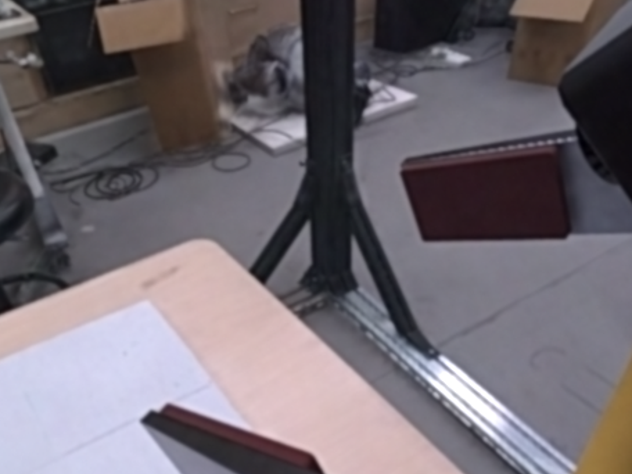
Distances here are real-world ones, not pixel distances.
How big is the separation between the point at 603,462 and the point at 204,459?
60 millimetres

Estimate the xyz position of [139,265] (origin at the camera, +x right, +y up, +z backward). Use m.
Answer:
(-0.186, -0.034, -0.593)

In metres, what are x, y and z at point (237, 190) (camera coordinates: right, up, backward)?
(-0.275, 0.138, -2.028)

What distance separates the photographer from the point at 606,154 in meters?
0.070

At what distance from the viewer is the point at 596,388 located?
123.1cm

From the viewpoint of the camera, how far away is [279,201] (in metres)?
1.953

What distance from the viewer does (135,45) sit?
1.956 m

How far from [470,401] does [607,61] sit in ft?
3.895

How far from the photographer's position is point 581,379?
4.121ft

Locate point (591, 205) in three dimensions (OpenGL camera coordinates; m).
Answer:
(0.064, 0.005, -0.142)

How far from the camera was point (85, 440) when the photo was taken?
14.86 inches

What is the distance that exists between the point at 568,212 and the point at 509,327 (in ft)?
4.400

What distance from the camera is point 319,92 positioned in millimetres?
1270

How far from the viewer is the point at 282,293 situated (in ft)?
4.860

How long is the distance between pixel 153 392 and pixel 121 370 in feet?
0.130

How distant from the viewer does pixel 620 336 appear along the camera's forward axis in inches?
53.82
